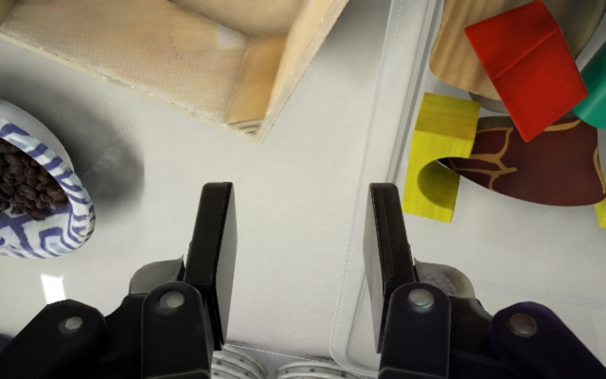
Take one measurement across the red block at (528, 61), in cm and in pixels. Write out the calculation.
Actual span ≈ 4.9 cm
Edge pixels: (502, 12), (559, 117)
Apparent span = sqrt((559 - 502)^2 + (117 - 12)^2) = 119 px
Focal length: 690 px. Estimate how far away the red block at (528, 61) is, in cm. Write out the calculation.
Depth = focal length * actual span / apparent span = 690 * 4.9 / 119 = 28.4 cm
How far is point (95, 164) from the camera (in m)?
0.431
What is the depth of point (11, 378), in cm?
11.8
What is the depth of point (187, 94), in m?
0.290
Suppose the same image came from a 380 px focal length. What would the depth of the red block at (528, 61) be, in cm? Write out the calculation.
Depth = focal length * actual span / apparent span = 380 * 4.9 / 119 = 15.6 cm
